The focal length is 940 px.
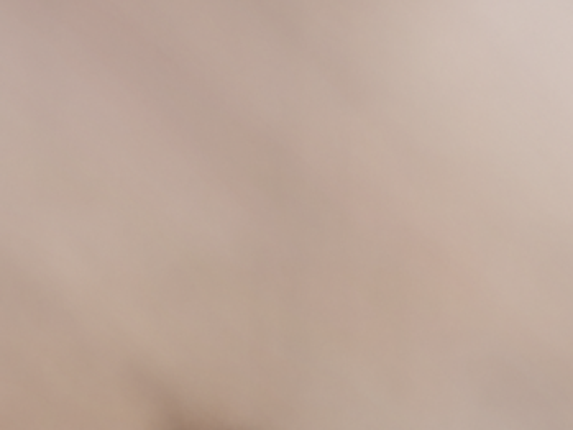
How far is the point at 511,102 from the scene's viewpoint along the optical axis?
17.1 cm

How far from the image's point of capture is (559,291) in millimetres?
170

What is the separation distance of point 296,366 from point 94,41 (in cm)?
6.7

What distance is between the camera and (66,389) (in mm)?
162

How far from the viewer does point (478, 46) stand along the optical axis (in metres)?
0.170

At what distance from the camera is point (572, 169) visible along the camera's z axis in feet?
0.561

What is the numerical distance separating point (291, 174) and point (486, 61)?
0.040 metres

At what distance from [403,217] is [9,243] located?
0.070 m

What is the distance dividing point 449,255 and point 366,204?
0.017m

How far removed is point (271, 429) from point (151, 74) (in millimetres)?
66

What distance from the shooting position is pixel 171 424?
16.4 centimetres

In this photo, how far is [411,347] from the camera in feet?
0.550

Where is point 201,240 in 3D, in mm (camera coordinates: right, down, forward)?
(-15, 4, 165)

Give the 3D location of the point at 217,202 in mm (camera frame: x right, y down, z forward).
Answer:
(-12, -2, 166)

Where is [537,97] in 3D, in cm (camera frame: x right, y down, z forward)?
(4.5, -2.1, 17.1)

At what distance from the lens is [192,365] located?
164 millimetres

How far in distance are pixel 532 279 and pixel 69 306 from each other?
82mm

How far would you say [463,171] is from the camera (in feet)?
0.556
